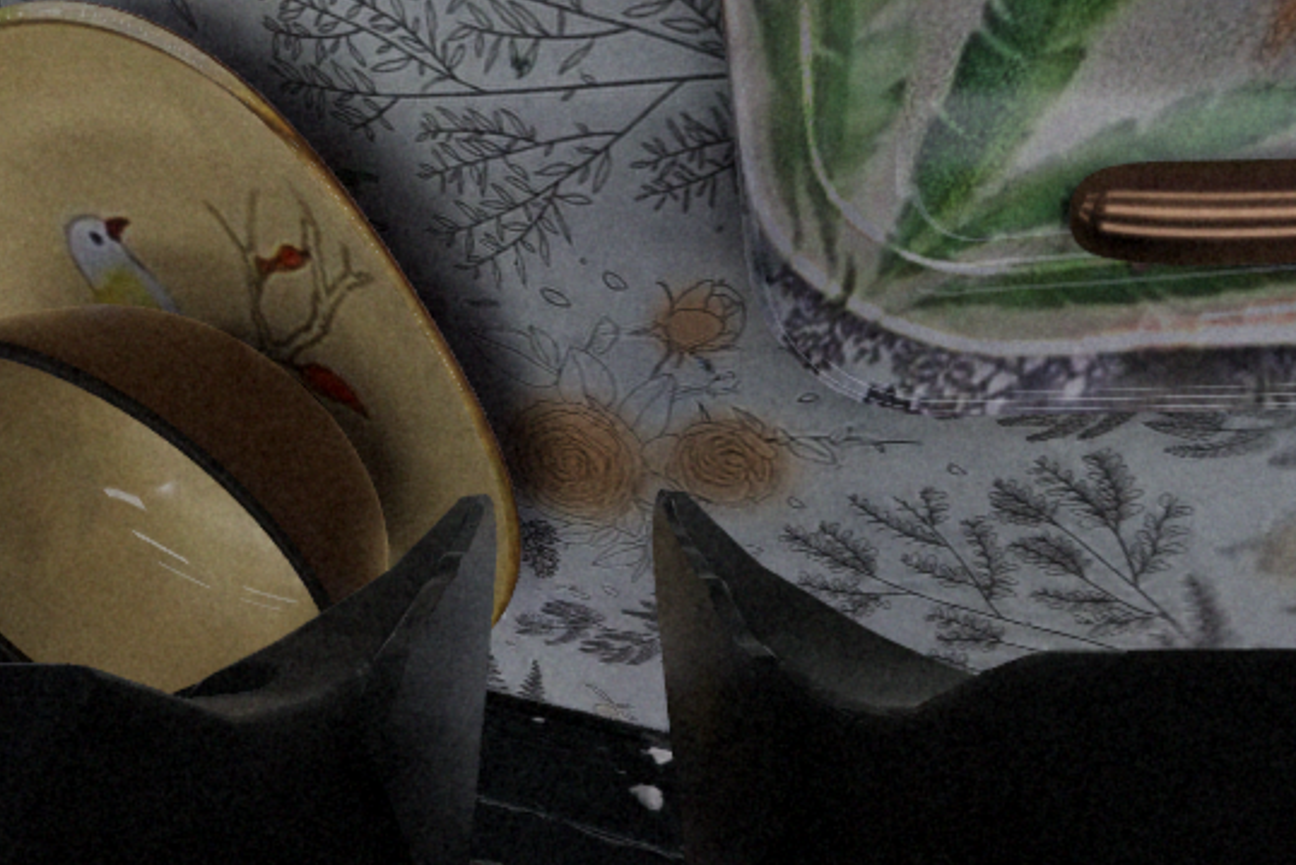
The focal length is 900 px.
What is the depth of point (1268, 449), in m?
0.179
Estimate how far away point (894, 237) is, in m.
0.170
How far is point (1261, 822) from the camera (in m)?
0.029
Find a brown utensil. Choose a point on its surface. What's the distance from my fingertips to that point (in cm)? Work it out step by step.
Where the fingertips would meet: pixel (570, 468), depth ≈ 14.3 cm
Brown utensil: pixel (1133, 220), depth ≈ 14.8 cm
Ahead = object depth − fingertip depth = 14.8 − 14.3 = 0.5 cm
Right of the fingertips ≈ 9.3 cm
Down from the fingertips ≈ -4.1 cm
Straight-line distance = √(ahead² + right² + down²) = √(0.5² + 9.3² + (-4.1)²) = 10.2 cm
